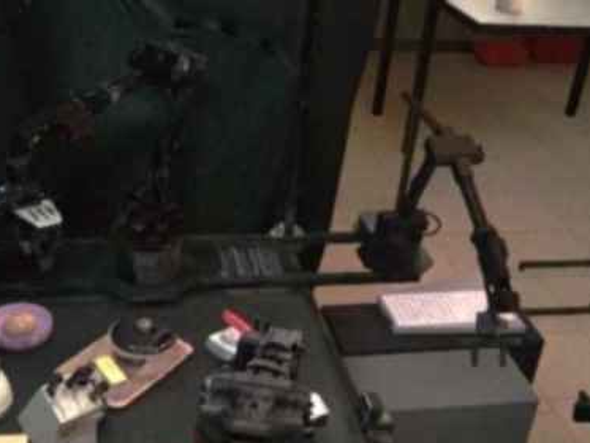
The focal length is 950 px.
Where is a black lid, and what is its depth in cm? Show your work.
Location: (141, 329)
Endpoints: (109, 334), (176, 334)
Size in pixels = 176 − 109 = 67 px
Physical size ≈ 11.3 cm
Depth = focal length × physical size ÷ size in pixels = 950 × 11.3 ÷ 67 = 160.2 cm
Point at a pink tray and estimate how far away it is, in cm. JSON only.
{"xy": [181, 350], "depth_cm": 168.1}
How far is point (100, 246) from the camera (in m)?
1.955
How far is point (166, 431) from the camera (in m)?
1.506
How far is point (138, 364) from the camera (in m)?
1.568
